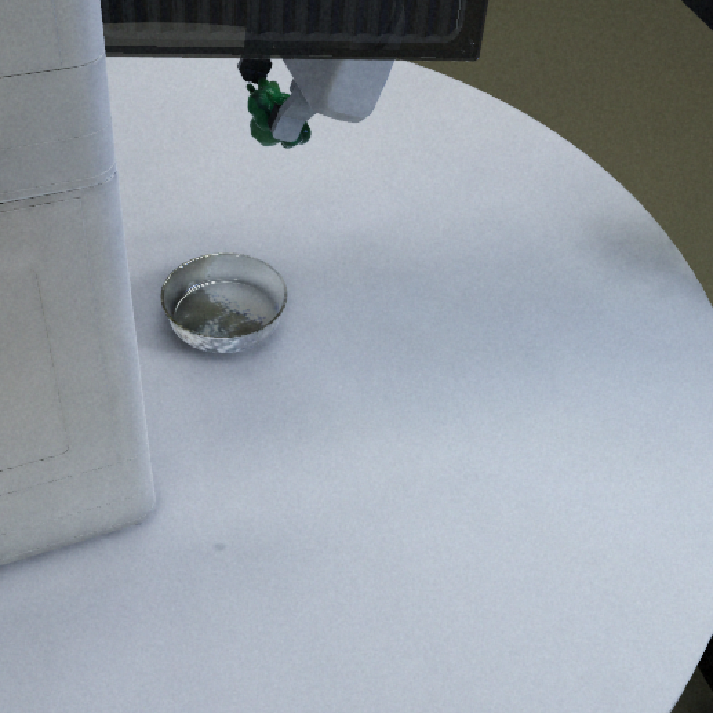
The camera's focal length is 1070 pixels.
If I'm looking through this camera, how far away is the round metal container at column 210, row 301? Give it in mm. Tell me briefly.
Close to 838 millimeters.
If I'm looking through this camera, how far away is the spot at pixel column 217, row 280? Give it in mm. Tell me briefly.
Close to 854 millimeters.
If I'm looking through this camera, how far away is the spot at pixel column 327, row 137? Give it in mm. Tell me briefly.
Close to 1008 millimeters.
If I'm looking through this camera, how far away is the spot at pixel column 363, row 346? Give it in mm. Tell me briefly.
Close to 818 millimeters.
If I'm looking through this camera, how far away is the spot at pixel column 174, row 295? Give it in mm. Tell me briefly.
Close to 831 millimeters.
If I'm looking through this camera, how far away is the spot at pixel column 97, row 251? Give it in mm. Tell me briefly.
Close to 531 millimeters.
